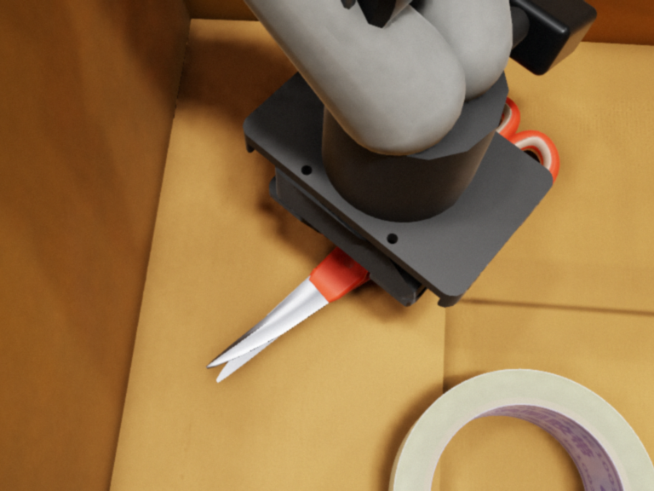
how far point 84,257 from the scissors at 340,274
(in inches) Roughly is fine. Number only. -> 5
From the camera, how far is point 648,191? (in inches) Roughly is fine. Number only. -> 14
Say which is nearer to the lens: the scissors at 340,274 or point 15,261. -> point 15,261
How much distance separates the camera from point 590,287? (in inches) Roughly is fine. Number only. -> 14
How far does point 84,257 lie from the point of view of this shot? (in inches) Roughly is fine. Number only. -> 11
